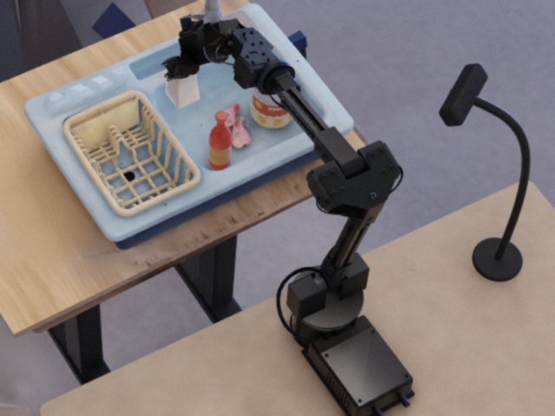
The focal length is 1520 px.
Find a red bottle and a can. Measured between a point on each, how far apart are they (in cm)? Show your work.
Red bottle: at (218, 136), depth ≈ 208.8 cm
Can: at (260, 116), depth ≈ 218.6 cm
Gap in the image plane ≈ 6.5 cm
Depth gap = 218.6 - 208.8 = 9.8 cm
Total distance = √(gap in the image plane² + depth gap²) = √(6.5² + 9.8²) = 11.8 cm
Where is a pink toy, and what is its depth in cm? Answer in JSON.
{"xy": [239, 136], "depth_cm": 216.6}
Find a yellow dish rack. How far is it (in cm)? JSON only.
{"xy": [90, 126], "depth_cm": 211.4}
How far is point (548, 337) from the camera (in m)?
2.094
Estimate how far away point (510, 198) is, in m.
2.226
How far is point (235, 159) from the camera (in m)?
2.165
